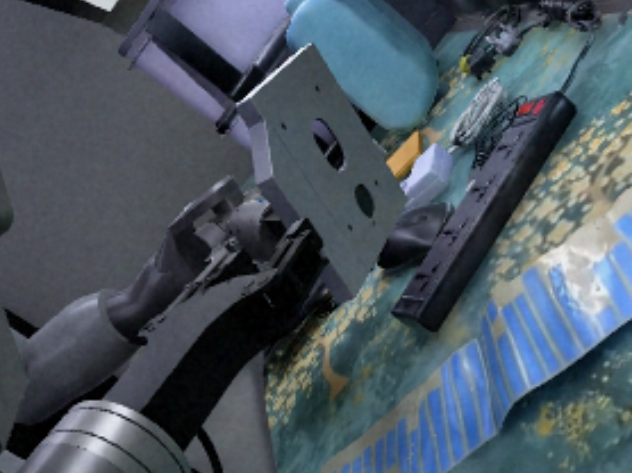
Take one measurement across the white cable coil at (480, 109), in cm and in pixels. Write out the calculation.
Real size ≈ 7.6 cm
Endpoints: (452, 143), (501, 86)
Apparent size = sqrt((501 - 452)^2 + (143 - 86)^2) = 75 px
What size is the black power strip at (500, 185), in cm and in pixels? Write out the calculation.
Real size ≈ 23.5 cm
Endpoints: (411, 327), (560, 91)
Apparent size = sqrt((560 - 411)^2 + (327 - 91)^2) = 279 px
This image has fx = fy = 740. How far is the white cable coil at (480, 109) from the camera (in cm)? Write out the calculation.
Depth = focal length * real size / apparent size = 740 * 7.6 / 75 = 75.0 cm
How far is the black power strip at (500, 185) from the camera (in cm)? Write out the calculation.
Depth = focal length * real size / apparent size = 740 * 23.5 / 279 = 62.3 cm
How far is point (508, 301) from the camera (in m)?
0.503
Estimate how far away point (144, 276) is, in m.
0.757
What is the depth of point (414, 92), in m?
0.950
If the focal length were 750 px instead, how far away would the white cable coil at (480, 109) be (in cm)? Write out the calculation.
Depth = focal length * real size / apparent size = 750 * 7.6 / 75 = 76.0 cm
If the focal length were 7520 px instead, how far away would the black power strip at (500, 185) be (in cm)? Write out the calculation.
Depth = focal length * real size / apparent size = 7520 * 23.5 / 279 = 633.4 cm
